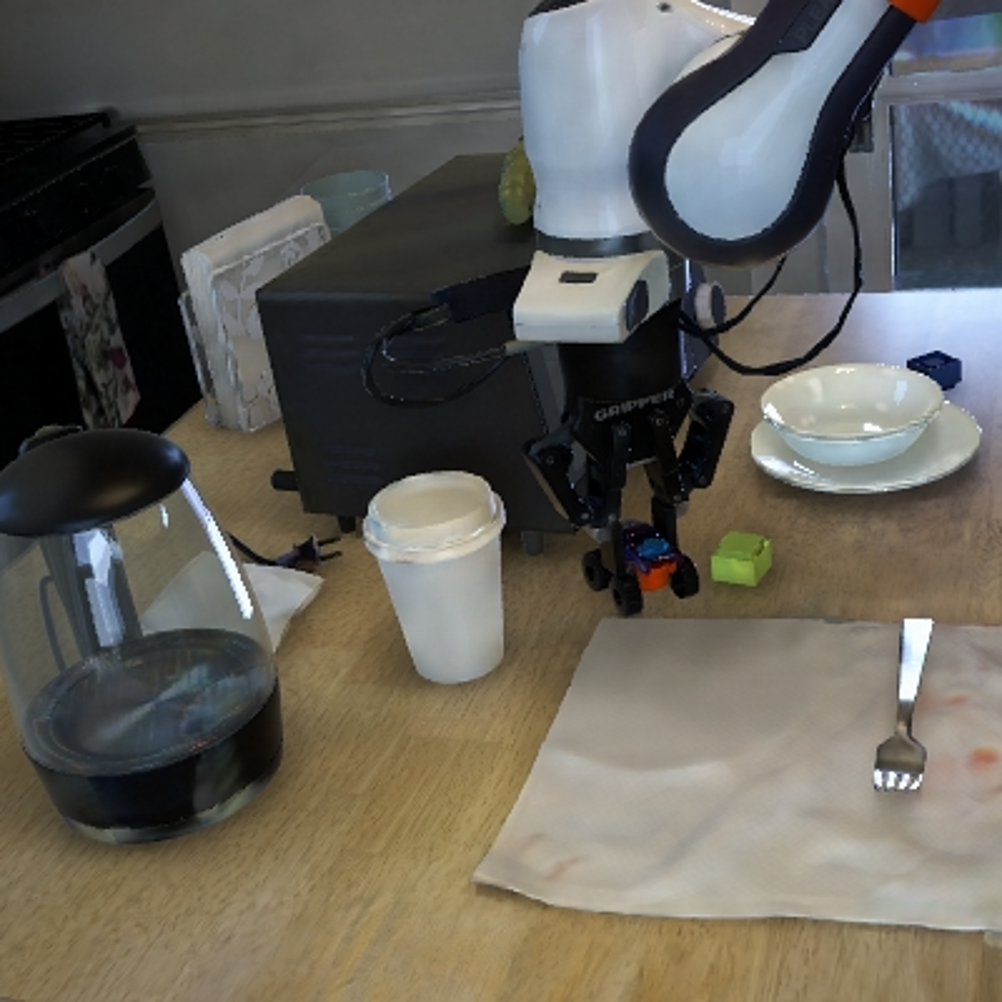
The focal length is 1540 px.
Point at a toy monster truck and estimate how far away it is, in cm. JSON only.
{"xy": [637, 539], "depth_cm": 96.9}
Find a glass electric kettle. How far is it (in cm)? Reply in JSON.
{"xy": [179, 687], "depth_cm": 84.6}
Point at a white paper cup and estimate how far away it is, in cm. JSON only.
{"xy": [457, 647], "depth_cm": 97.4}
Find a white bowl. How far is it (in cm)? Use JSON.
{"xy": [835, 399], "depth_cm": 123.4}
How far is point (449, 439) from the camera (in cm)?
110.8
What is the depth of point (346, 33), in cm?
262.7
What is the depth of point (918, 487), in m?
1.135
